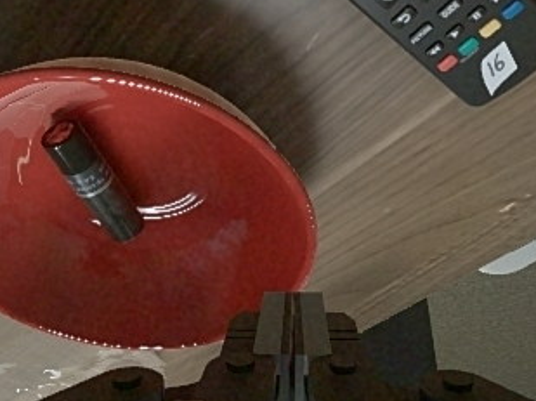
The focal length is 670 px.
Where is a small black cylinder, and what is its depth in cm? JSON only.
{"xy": [56, 139], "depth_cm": 27.5}
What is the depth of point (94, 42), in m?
0.268
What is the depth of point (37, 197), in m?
0.314
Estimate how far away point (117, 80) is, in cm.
21.4
